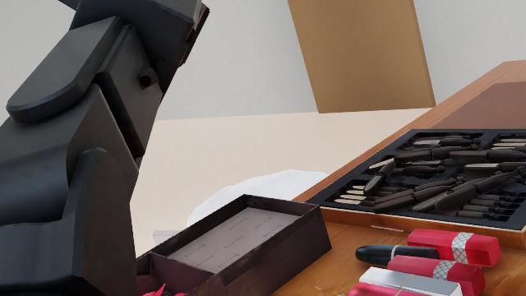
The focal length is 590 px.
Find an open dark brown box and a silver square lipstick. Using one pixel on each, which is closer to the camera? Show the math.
Open dark brown box: at (155, 266), depth ≈ 58.0 cm
Silver square lipstick: at (441, 289), depth ≈ 42.2 cm
Compare the depths: 42.2 < 58.0
Answer: silver square lipstick
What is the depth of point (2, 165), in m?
0.28
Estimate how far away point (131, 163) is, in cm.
34.7
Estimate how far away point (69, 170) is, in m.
0.27
